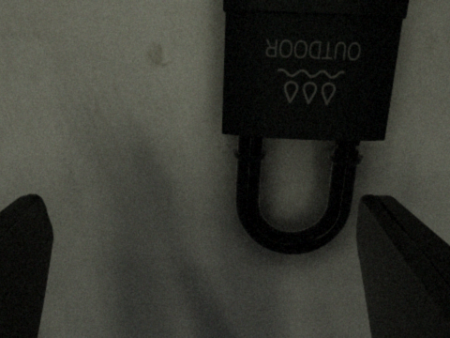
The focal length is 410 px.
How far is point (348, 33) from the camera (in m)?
0.123
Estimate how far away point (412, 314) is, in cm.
7.1
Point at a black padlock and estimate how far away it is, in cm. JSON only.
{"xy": [331, 45], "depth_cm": 12.4}
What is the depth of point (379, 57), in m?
0.126
